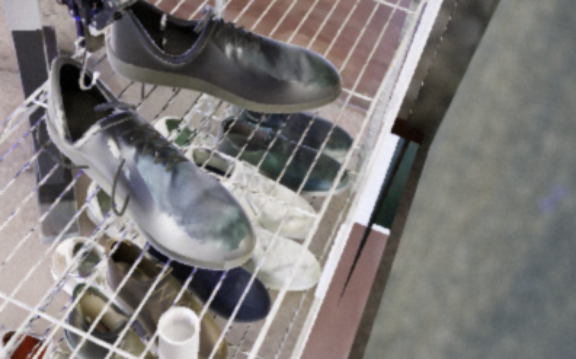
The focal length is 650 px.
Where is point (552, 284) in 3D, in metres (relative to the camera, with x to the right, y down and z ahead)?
(0.160, 0.064, 0.397)

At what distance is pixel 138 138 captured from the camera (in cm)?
68.9

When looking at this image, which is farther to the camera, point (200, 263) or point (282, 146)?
point (282, 146)

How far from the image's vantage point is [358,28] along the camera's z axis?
6.567ft

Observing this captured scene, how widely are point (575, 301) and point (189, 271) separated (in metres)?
0.848

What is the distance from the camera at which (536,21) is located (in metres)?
0.833

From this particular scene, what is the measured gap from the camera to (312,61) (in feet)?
2.815

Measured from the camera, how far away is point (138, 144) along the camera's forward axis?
0.688 meters

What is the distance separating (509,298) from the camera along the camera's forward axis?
0.473 metres

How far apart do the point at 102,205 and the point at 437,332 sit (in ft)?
2.972

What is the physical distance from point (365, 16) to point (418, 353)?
148.3cm

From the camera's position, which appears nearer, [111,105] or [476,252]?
[476,252]

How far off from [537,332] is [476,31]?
121.3 centimetres

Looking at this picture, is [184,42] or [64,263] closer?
[184,42]

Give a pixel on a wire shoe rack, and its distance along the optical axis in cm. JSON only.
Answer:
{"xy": [170, 329], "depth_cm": 35.9}

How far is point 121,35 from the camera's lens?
830 millimetres

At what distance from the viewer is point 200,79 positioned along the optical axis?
862mm

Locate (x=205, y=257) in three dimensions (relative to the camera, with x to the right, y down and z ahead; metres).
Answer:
(-0.086, 0.082, 0.681)
